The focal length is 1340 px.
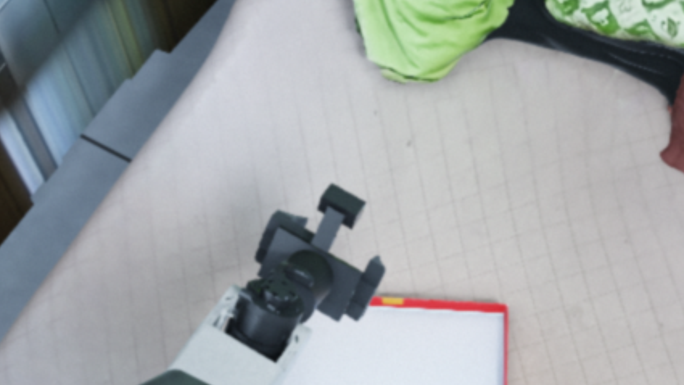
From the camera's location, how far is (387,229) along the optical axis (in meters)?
1.71

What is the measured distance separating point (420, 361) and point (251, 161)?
14.06 inches

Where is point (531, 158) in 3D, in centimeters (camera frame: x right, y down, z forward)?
(24.5, -4.4, 174.5)

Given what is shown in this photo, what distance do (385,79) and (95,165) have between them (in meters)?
0.66

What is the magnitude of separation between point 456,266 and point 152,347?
0.39 m

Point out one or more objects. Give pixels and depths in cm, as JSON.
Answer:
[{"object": "black cloth", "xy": [533, 23], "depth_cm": 176.8}]

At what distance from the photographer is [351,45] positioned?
1847mm

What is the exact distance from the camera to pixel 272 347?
4.264 feet

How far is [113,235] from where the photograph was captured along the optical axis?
1.72m

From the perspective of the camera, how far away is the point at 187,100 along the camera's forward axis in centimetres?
182.9

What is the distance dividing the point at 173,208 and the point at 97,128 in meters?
0.61

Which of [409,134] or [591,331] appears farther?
[409,134]

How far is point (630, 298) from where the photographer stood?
5.410ft

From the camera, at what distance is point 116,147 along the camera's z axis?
2.27 metres

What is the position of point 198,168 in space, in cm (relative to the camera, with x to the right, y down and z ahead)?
(-18.9, -3.2, 176.6)

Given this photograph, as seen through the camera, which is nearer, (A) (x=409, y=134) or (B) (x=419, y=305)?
(B) (x=419, y=305)

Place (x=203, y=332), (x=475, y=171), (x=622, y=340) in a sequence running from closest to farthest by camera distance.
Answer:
(x=203, y=332)
(x=622, y=340)
(x=475, y=171)

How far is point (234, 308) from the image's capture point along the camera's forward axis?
4.320 ft
